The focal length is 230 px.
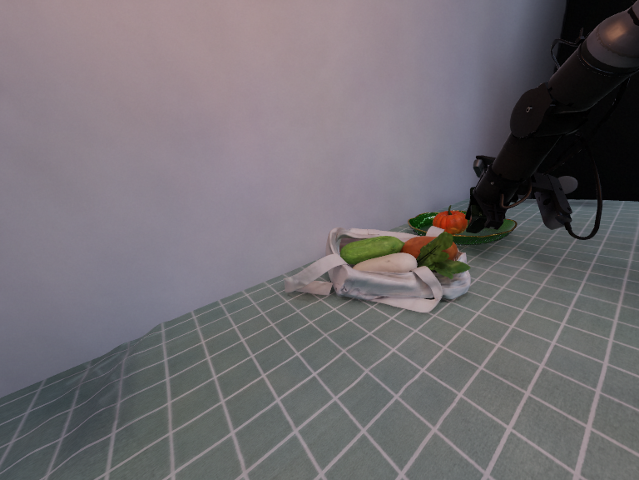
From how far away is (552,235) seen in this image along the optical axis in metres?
0.557

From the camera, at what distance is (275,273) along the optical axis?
514 millimetres

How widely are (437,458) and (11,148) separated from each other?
54.0cm

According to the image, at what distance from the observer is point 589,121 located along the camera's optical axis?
4.590 ft

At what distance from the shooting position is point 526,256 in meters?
0.474

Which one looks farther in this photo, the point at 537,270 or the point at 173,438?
the point at 537,270

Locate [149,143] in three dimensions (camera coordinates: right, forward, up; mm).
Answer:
(-253, 340, 143)

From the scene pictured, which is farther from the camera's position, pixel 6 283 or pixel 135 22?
pixel 135 22

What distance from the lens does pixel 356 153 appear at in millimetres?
590

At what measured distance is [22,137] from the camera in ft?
0.883

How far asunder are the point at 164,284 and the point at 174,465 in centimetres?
26.3

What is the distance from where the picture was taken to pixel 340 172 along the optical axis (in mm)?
570

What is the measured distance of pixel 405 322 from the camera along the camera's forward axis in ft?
1.080

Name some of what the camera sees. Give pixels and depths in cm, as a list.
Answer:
- white cloth bag (396,295): 37.2 cm

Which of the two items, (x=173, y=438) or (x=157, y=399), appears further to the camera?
(x=157, y=399)

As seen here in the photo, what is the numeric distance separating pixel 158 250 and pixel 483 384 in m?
0.471

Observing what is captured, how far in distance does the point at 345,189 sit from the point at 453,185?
61.4cm

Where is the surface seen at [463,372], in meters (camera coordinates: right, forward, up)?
(0.157, 0.248, -0.143)
